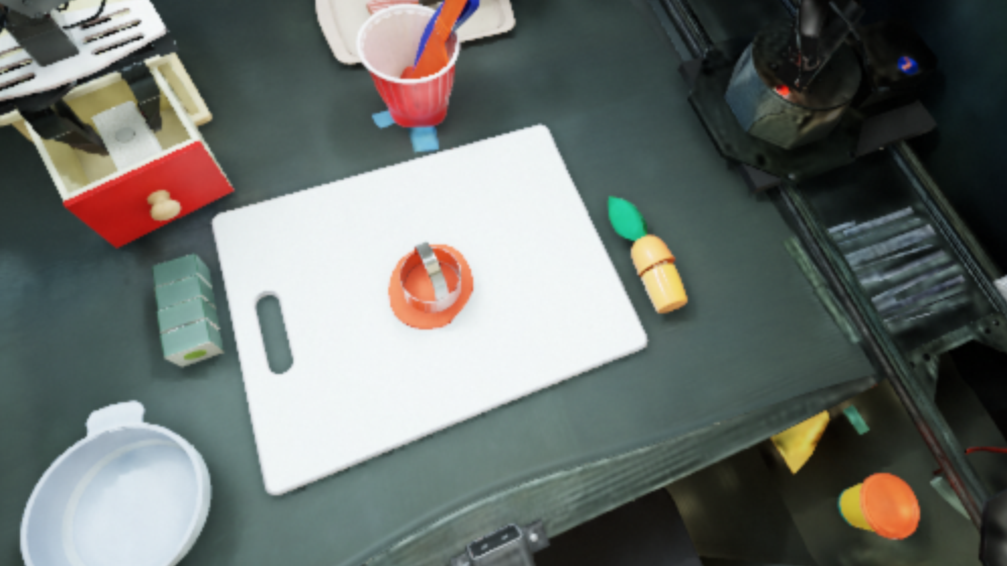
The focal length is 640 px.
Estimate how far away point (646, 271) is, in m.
0.657
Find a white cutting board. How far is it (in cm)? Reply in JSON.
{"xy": [407, 376], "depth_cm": 59.3}
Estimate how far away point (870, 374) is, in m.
0.661
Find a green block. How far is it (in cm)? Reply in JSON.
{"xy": [187, 352], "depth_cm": 55.4}
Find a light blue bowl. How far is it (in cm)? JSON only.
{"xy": [87, 498], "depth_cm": 52.0}
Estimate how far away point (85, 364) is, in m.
0.568
